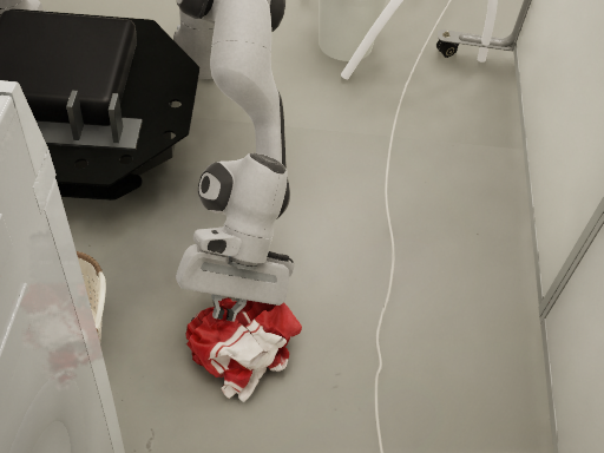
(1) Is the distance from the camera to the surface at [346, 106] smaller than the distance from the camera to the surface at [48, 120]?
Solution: No.
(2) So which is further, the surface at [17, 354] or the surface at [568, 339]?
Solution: The surface at [568, 339] is deeper.
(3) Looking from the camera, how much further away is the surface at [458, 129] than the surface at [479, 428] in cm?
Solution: The surface at [458, 129] sits 52 cm further back.
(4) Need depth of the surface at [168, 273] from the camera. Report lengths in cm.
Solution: I'd say 149 cm.
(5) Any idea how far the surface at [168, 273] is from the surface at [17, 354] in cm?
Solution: They're about 88 cm apart.
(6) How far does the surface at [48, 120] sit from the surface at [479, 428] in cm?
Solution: I get 104 cm.
